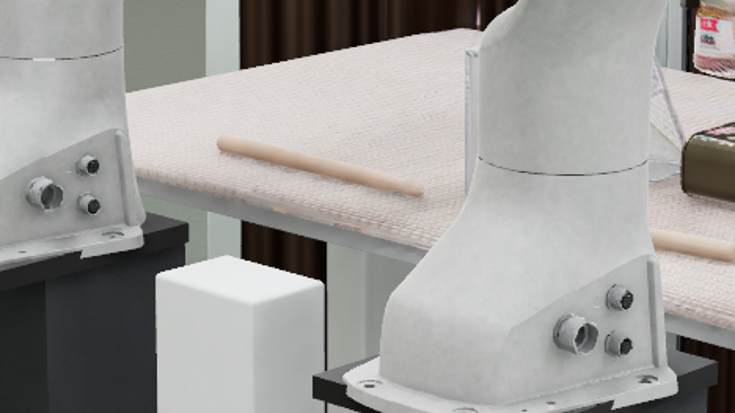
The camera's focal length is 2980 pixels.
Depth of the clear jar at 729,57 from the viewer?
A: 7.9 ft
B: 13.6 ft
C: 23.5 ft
A: 7.9 ft
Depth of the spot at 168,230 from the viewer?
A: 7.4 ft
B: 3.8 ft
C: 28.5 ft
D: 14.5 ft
A: 7.4 ft
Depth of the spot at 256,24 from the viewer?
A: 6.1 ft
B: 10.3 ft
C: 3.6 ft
B: 10.3 ft
